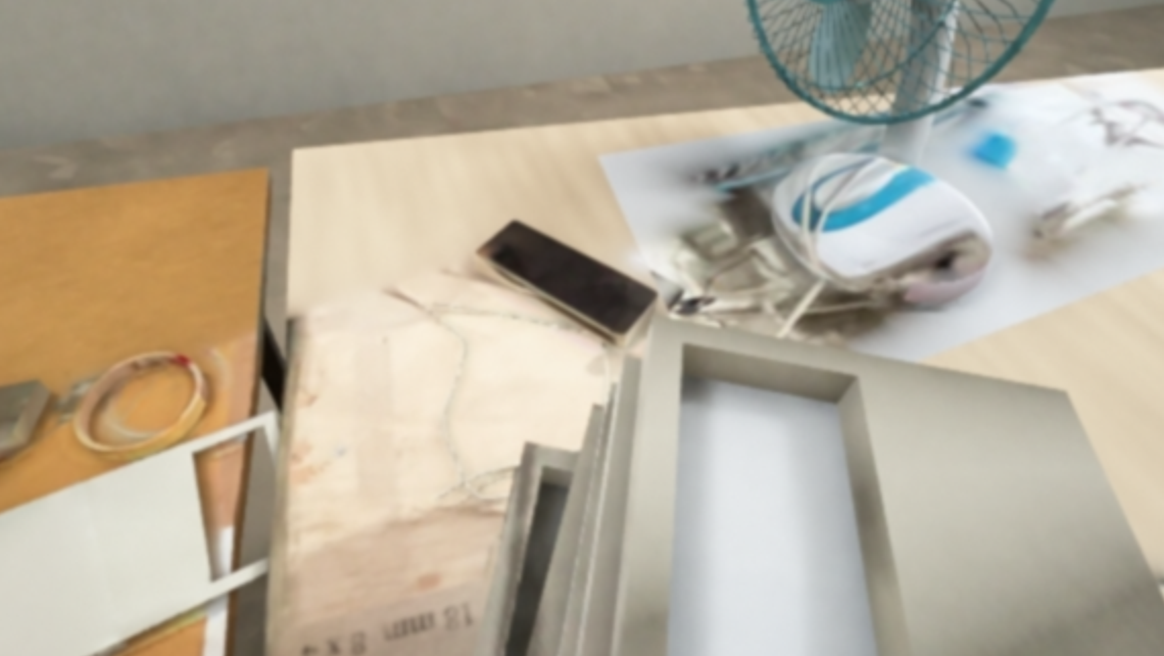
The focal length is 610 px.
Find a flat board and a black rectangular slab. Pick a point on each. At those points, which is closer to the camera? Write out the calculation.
Flat board: pixel (11, 571), depth ≈ 38.4 cm
Black rectangular slab: pixel (542, 260), depth ≈ 55.2 cm
Comparison: 38.4 < 55.2
Answer: flat board
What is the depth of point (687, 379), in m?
0.196
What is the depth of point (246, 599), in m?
1.164
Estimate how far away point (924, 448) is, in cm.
16.4
